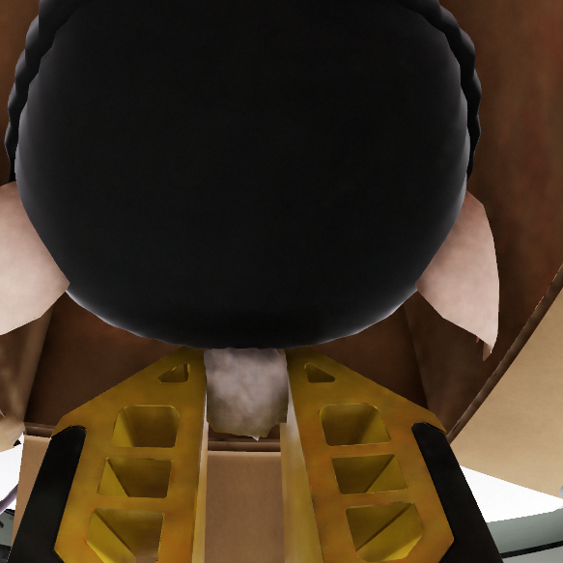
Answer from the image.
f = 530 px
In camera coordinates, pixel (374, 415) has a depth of 9.7 cm.
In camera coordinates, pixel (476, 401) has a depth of 13.7 cm.
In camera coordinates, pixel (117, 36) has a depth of 7.2 cm.
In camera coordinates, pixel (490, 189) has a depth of 13.1 cm.
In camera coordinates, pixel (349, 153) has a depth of 7.6 cm.
